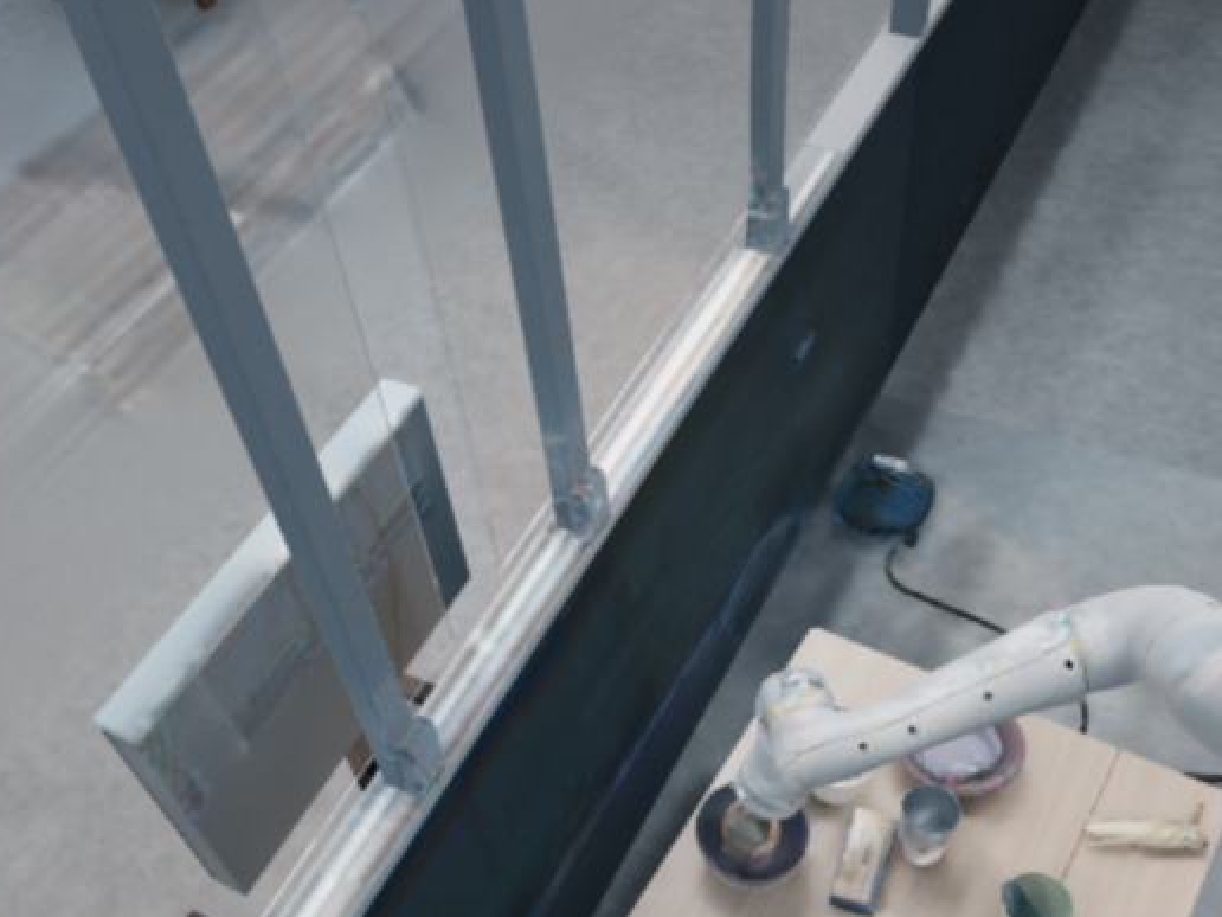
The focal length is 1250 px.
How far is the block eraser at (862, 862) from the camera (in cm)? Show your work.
Actual size ~ 13.4 cm
Endpoints: (849, 909), (877, 812)
Size in the image = sqrt((877 - 849)**2 + (909 - 812)**2) = 101 px
Depth = focal length * actual size / size in the image = 1250 * 13.4 / 101 = 165.8 cm
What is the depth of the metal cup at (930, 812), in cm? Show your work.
Actual size ~ 10.5 cm
Endpoints: (930, 784), (930, 864)
Size in the image = 864 - 784 = 80 px
Depth = focal length * actual size / size in the image = 1250 * 10.5 / 80 = 164.1 cm
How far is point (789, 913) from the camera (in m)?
1.573
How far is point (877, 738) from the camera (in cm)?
126.1
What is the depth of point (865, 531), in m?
2.477
